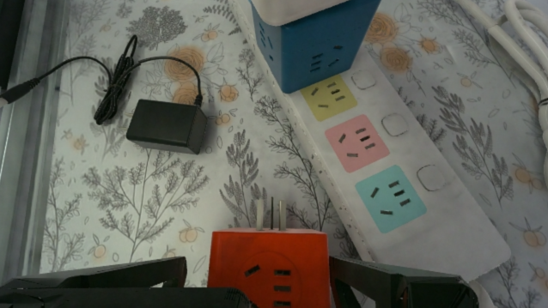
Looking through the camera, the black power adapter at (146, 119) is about 16.5 centimeters away.
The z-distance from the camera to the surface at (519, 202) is 16.4 centimeters.
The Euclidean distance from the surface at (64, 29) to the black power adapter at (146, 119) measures 22.3 centimeters.
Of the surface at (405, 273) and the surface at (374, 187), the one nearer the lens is the surface at (405, 273).
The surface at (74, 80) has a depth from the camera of 21.0 centimeters.
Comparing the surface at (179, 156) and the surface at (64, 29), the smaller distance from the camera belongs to the surface at (179, 156).
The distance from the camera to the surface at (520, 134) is 18.0 centimeters.
